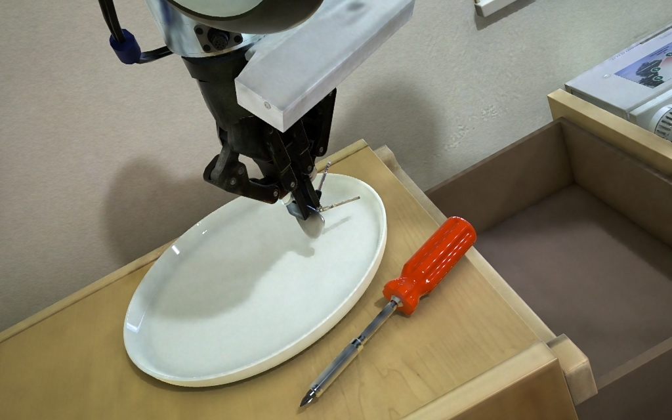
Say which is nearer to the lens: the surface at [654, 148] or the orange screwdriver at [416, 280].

The orange screwdriver at [416, 280].

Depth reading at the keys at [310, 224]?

53.8 centimeters.

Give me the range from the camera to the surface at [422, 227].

54.8 centimeters.

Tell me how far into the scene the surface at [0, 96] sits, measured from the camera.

69.3 centimeters.

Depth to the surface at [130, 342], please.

55.7 centimeters.

